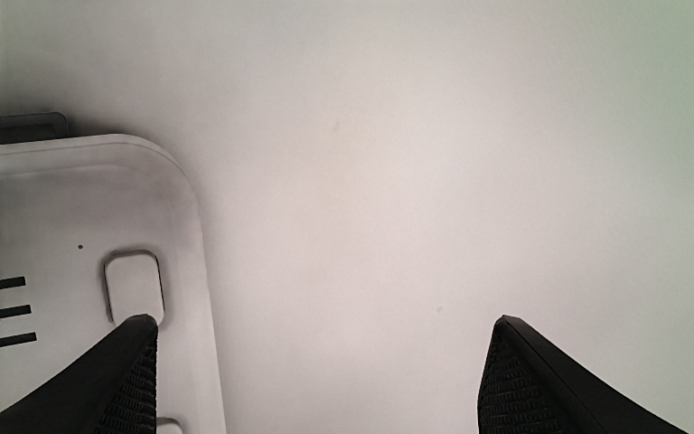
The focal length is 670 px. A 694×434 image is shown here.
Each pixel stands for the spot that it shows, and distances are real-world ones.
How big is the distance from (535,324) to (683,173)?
73 millimetres

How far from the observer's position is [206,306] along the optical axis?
0.158 metres

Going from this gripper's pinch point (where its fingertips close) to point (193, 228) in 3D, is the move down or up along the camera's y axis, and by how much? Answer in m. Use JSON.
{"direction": "up", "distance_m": 0.024}

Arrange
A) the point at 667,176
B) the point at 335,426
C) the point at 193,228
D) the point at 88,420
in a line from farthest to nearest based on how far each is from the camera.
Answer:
the point at 667,176
the point at 335,426
the point at 193,228
the point at 88,420

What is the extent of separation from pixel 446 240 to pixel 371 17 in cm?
6.9

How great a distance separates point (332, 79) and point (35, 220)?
0.273ft

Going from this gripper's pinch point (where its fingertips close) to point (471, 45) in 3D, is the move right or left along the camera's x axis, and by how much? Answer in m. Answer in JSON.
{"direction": "right", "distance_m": 0.038}

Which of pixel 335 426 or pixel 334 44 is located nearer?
pixel 334 44

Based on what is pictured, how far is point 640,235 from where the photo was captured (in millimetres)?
229

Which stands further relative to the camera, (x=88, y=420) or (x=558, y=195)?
(x=558, y=195)

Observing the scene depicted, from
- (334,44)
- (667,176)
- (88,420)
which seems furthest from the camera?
(667,176)

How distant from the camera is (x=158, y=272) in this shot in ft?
0.510

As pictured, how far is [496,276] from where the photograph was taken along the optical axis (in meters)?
0.213

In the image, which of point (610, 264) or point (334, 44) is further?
point (610, 264)

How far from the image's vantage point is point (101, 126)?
0.164 metres

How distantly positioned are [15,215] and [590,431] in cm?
11.6

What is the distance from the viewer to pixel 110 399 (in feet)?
0.300

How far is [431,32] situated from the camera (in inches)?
7.38

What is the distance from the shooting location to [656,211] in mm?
229

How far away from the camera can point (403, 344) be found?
8.17 inches

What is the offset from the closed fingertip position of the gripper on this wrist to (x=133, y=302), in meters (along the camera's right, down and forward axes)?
(-0.045, -0.008, 0.027)

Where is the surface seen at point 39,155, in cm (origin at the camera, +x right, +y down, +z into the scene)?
(-6.4, -1.3, 13.8)

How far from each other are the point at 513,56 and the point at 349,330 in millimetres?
95

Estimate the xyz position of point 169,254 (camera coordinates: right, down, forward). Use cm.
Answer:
(-4.0, 0.8, 14.9)

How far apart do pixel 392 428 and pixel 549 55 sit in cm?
12.6

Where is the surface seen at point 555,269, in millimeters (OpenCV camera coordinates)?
(69, 17, 220)

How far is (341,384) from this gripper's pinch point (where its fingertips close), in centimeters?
8.7
